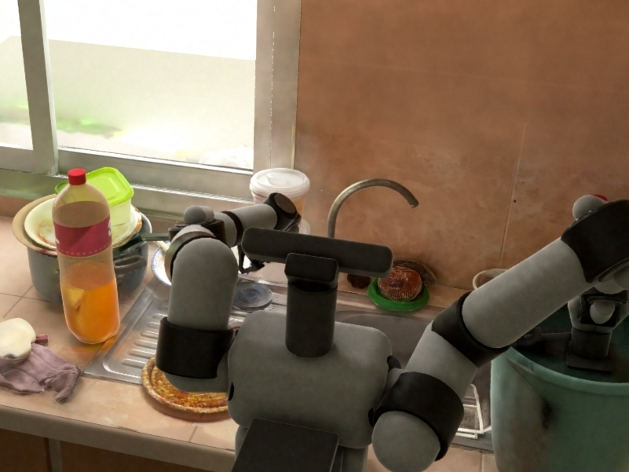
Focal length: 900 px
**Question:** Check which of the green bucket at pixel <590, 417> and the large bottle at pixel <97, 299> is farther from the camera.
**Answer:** the large bottle

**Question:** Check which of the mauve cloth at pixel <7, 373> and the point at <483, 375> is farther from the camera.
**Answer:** the point at <483, 375>

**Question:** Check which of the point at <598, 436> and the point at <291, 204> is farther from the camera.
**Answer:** the point at <291, 204>

